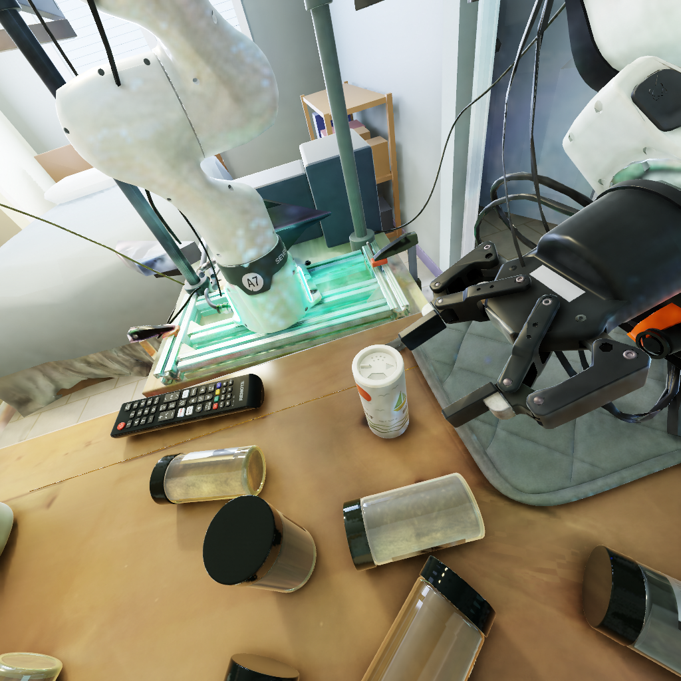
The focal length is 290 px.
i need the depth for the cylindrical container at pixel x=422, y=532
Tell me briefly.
Looking through the camera, the cylindrical container at pixel x=422, y=532 is about 19.5 cm away.
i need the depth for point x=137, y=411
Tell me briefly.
Looking through the camera, point x=137, y=411 is about 34.4 cm away.
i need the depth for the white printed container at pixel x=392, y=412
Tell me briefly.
Looking through the camera, the white printed container at pixel x=392, y=412 is about 24.6 cm away.
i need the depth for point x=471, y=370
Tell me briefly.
Looking through the camera, point x=471, y=370 is about 30.5 cm away.
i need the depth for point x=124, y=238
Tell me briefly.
Looking through the camera, point x=124, y=238 is about 143.8 cm away.
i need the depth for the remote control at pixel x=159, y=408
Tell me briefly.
Looking through the camera, the remote control at pixel x=159, y=408 is about 33.8 cm away.
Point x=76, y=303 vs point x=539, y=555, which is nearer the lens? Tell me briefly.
Of the two, point x=76, y=303 and point x=539, y=555, the one nearest the camera is point x=539, y=555.
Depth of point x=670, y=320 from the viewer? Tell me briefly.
Looking through the camera, point x=670, y=320 is about 20.1 cm away.
